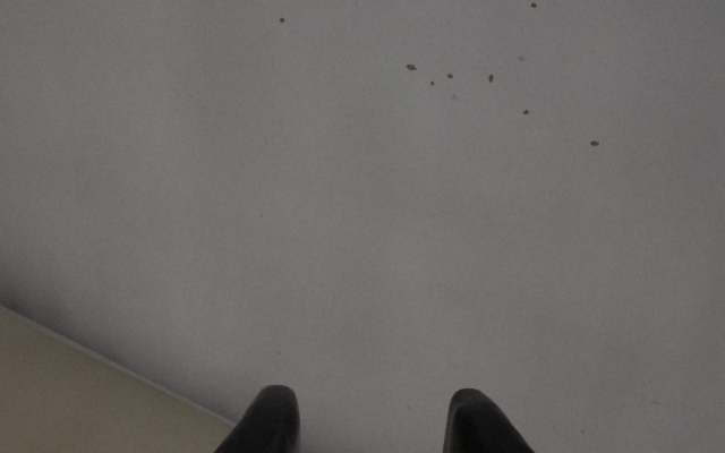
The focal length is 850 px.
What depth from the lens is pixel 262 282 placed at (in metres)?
0.511

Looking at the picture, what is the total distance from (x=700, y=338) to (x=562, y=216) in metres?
0.078

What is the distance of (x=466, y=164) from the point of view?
39.8cm

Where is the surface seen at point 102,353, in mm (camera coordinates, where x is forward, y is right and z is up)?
(646, -198, -97)

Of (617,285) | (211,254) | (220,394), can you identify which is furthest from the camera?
(220,394)

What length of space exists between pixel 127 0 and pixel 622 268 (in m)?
0.306

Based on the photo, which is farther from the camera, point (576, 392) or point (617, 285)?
point (576, 392)

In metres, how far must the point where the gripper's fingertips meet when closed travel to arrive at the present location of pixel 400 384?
0.362

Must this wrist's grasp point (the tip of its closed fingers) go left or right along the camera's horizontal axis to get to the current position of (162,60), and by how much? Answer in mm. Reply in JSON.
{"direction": "left", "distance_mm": 115}

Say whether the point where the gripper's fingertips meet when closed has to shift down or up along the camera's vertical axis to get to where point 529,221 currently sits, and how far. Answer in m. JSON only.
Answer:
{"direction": "up", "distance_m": 0.035}

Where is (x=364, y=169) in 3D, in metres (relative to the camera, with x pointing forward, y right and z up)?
(0.433, 0.001, 0.029)

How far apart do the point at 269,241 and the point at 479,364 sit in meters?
0.141

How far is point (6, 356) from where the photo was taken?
2.127 ft

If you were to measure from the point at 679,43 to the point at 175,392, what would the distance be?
430 mm

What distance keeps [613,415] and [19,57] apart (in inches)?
16.74

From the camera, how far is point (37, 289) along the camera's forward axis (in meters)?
0.661

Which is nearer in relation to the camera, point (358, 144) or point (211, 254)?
point (358, 144)

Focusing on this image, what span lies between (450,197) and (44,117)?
11.97 inches

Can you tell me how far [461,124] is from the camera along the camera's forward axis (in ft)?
1.280

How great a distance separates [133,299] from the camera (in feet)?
1.949

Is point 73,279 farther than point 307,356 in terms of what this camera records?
Yes

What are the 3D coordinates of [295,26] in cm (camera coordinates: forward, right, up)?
(42.1, -3.3, 9.9)

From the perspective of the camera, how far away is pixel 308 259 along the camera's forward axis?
481 millimetres

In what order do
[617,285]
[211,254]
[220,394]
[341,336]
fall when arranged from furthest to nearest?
1. [220,394]
2. [211,254]
3. [341,336]
4. [617,285]

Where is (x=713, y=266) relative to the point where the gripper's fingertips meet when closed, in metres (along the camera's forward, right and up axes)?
(0.227, 0.144, 0.016)

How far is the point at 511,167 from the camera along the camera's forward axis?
1.263 feet

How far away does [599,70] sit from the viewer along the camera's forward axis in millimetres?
344
